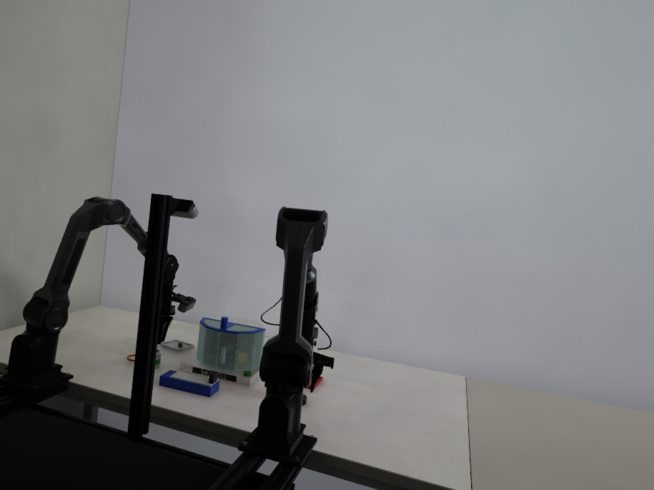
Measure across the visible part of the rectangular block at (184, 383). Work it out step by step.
True span ~ 15.1 cm
Opposite edges: (159, 383), (219, 384)
Span in pixels = sqrt((219 - 159)**2 + (384 - 383)**2) = 60 px
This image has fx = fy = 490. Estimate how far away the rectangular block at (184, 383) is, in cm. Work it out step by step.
Distance = focal length * true span / span in pixels = 490 * 15.1 / 60 = 123.3 cm
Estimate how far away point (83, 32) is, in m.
1.716
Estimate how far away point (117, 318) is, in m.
1.795
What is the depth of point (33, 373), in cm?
107.8
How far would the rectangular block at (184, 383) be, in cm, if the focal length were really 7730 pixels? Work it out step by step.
Distance = focal length * true span / span in pixels = 7730 * 15.1 / 60 = 1945.4 cm
